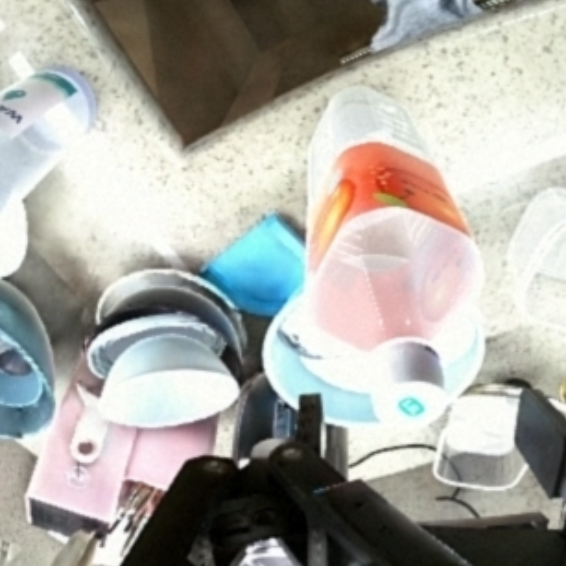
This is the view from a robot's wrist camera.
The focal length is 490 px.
Does the water bottle at column 52, row 117 or the plastic bottle at column 382, row 294 sit farther from the camera?
water bottle
Is point column 507, row 500 further back in the scene than point column 231, row 286? (Y/N)
Y
Quick check: how far is the plastic bottle at column 382, row 294 from point column 203, row 555 (inches)? Round it. Digits only.
6
I'd like the distance from the camera to point column 356, row 74. Measure in inches. Round it. Digits only.
16
Does point column 203, row 555 lie farther from the camera than point column 264, row 177? (Y/N)
N
Is point column 144, row 240 out past 40 inches from the camera? (Y/N)
N
Looking at this photo, what's the depth of point column 43, row 238 (inches)? Round it. Digits only.
20
